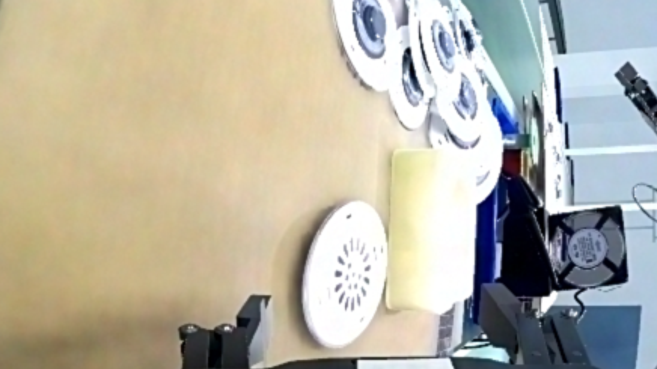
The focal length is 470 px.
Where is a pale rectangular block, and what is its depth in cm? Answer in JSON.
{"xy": [437, 240], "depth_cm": 31.5}
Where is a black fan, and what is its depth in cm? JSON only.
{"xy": [573, 234], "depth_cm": 63.1}
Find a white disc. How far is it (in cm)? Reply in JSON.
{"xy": [347, 282], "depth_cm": 25.6}
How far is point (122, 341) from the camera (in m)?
0.137
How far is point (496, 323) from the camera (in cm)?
12.8
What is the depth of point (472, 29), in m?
0.462
